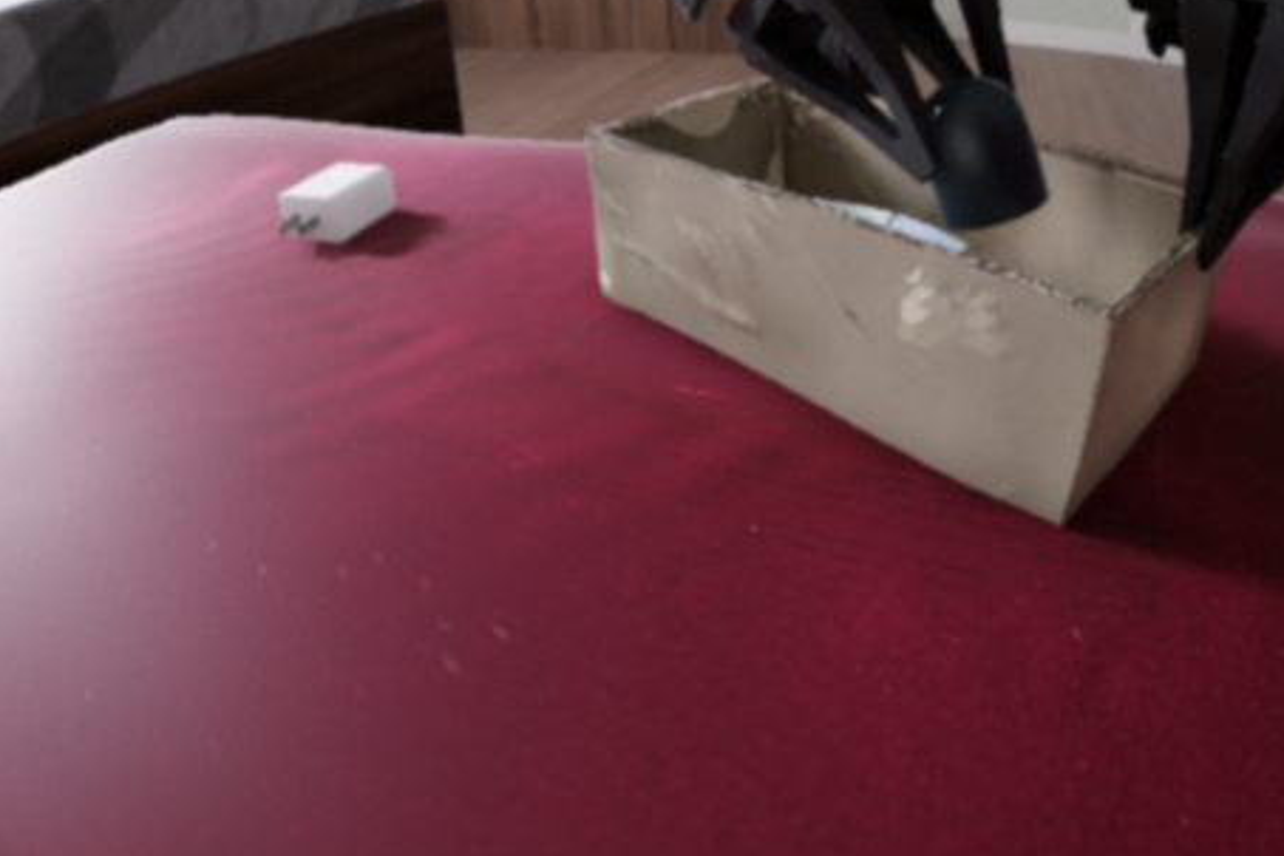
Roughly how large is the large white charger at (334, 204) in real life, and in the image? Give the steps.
Physical size ≈ 6.2 cm
Edge pixels: (281, 204), (396, 204)
Apparent size = 396 − 281 = 115 px
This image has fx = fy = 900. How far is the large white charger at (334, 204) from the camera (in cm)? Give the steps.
Distance from the camera = focal length × physical size ÷ apparent size = 900 × 6.2 ÷ 115 = 48.5 cm
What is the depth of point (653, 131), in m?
0.358
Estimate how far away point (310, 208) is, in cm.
44.6
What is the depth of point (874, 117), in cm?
26.8
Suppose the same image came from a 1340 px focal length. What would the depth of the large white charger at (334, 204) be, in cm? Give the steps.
Distance from the camera = focal length × physical size ÷ apparent size = 1340 × 6.2 ÷ 115 = 72.2 cm
